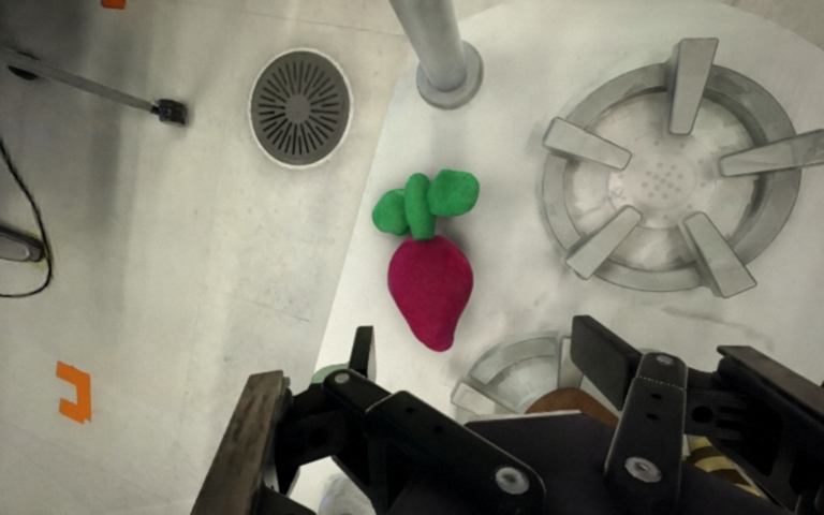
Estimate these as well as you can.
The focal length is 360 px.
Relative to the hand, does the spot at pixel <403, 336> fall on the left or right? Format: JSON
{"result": "left"}
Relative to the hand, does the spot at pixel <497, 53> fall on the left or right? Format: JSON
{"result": "right"}
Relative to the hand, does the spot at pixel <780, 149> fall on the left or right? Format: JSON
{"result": "right"}
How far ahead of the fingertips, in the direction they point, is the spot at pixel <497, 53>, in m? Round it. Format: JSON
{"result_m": 0.10}
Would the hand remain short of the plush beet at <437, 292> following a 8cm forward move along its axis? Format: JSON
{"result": false}
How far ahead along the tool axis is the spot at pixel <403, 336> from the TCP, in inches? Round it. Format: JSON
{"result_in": 4}
